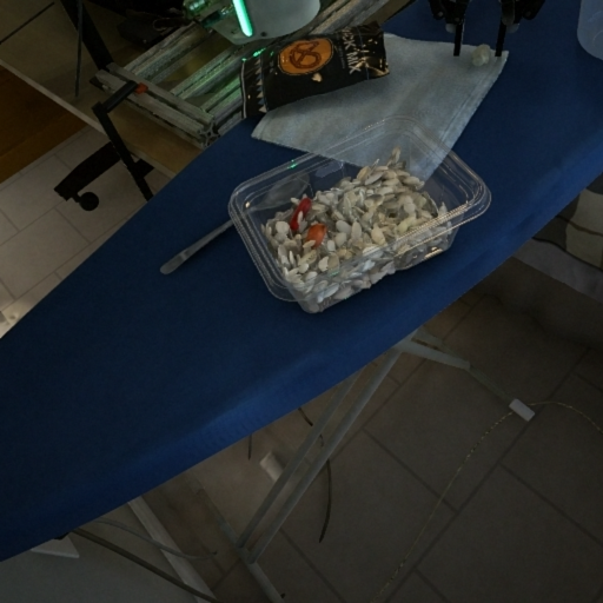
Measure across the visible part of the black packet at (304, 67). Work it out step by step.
Physical size ~ 17.8 cm
Opposite edges: (240, 86), (383, 44)
Apparent size = sqrt((383 - 240)**2 + (86 - 44)**2) = 149 px
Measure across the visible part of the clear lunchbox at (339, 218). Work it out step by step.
Physical size ~ 18.5 cm
Opposite edges: (253, 260), (461, 160)
Apparent size = sqrt((461 - 253)**2 + (260 - 160)**2) = 231 px
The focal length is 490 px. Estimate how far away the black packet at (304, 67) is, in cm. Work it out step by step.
Depth = focal length * physical size / apparent size = 490 * 17.8 / 149 = 58.5 cm
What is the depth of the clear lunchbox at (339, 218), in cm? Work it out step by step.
Depth = focal length * physical size / apparent size = 490 * 18.5 / 231 = 39.2 cm
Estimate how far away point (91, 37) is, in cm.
78.8
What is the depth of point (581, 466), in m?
1.150
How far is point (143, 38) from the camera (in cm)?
89.0
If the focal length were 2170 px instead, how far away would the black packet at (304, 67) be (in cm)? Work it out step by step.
Depth = focal length * physical size / apparent size = 2170 * 17.8 / 149 = 259.2 cm
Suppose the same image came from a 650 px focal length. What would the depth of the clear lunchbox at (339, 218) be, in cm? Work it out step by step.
Depth = focal length * physical size / apparent size = 650 * 18.5 / 231 = 52.1 cm
